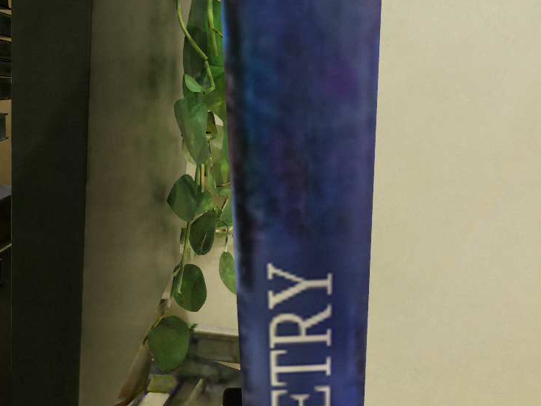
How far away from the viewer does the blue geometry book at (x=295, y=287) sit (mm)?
92 mm
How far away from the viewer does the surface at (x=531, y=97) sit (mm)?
620 mm
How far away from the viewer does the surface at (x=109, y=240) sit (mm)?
269 mm
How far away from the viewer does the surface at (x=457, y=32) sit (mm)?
595 mm
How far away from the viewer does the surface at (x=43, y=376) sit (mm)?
239 mm
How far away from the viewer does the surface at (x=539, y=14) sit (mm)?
594 mm
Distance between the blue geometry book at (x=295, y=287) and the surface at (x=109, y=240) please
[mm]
206 mm
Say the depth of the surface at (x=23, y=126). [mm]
206 mm
